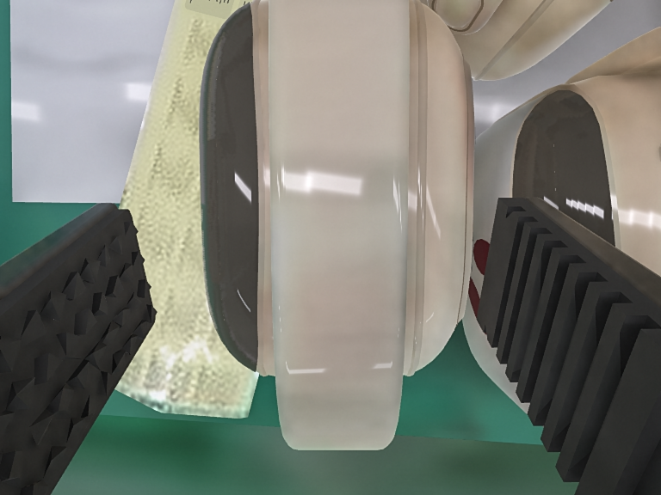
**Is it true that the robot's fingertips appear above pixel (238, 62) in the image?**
no

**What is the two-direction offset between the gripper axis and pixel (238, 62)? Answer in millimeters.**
19 millimeters left; 30 millimeters up

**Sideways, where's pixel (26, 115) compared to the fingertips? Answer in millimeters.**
129 millimeters left

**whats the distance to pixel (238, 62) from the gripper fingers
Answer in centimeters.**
5.6 centimeters

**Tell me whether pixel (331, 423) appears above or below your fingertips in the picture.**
below

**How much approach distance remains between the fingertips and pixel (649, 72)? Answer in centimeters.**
4.9 centimeters

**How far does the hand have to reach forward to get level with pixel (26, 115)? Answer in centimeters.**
12.5 centimeters

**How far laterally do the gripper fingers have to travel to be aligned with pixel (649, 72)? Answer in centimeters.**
8.2 centimeters right

